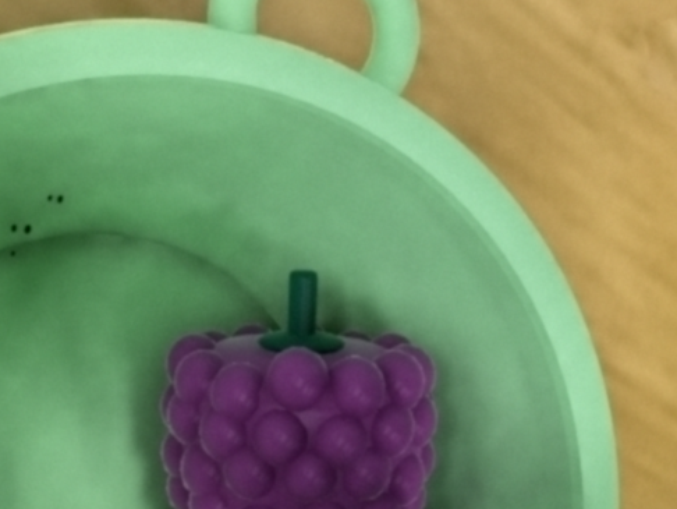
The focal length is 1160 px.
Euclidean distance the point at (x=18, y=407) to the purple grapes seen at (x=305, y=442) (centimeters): 5.5
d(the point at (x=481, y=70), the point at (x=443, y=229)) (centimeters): 6.6
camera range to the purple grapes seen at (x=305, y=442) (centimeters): 18.9
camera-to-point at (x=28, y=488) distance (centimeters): 20.7
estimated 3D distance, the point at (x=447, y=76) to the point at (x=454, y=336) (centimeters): 6.2
